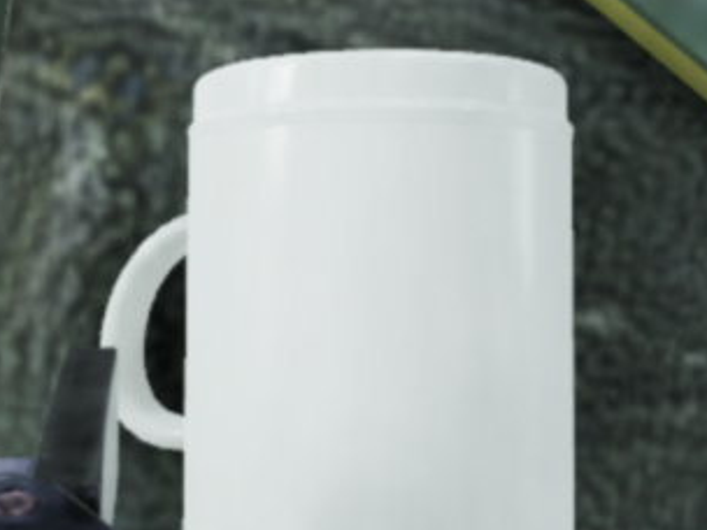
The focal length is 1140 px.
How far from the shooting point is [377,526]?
176 mm

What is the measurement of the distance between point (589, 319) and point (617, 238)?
18mm

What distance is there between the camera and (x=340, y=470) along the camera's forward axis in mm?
177

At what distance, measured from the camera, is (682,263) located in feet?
0.832

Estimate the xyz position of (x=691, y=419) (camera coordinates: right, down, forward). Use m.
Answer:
(0.071, 0.032, 0.254)

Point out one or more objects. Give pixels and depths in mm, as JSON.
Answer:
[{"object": "white mug", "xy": [450, 238], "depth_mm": 178}]

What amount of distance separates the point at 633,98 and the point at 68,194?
4.85 inches

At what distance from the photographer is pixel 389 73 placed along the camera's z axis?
177 mm

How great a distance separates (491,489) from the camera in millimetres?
181

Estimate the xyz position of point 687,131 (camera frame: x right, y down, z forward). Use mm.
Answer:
(71, -29, 253)

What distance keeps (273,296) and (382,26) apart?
88 mm

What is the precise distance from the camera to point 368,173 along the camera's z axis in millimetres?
177

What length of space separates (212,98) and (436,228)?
0.150 ft

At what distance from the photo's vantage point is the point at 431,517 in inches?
6.98

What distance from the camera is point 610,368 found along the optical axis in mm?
252
